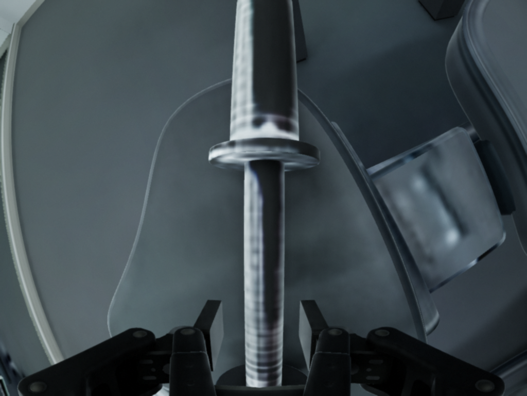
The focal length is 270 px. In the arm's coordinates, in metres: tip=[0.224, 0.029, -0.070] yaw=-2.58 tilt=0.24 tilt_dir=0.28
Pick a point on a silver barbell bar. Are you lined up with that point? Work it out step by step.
Silver barbell bar: pixel (256, 78)
Going straight down, the gripper lands at: (267, 310)
Offset right in the picture: about -0.005 m
Offset up in the picture: about 0.141 m
Picture right, in the arm's axes = (cos(yaw), sin(yaw)) = (cos(-2.58), sin(-2.58)) = (-0.846, -0.533)
Picture up, in the arm's axes = (-sin(yaw), cos(yaw)) = (0.533, -0.846)
Move = offset right * picture right + offset up * picture up = -0.005 * (-0.846, -0.533) + 0.141 * (0.533, -0.846) = (0.079, -0.117) m
New position = tip + move = (0.224, 0.029) + (0.079, -0.117) = (0.303, -0.088) m
Length of the move = sqrt(0.079^2 + (-0.117)^2) = 0.141 m
Lined up (within 0.02 m)? 0.141 >= 0.02, so no
